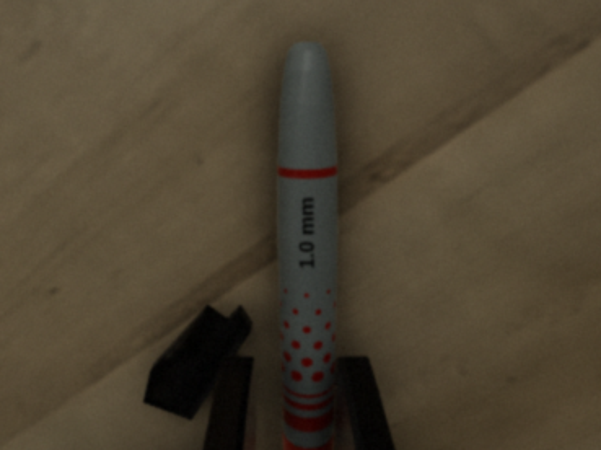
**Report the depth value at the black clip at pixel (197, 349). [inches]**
3.9

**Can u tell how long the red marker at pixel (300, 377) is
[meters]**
0.085

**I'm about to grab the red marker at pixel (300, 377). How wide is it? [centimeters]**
1.2

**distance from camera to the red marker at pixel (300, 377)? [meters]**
0.092

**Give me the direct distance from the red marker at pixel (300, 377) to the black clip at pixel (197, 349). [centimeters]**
2.5

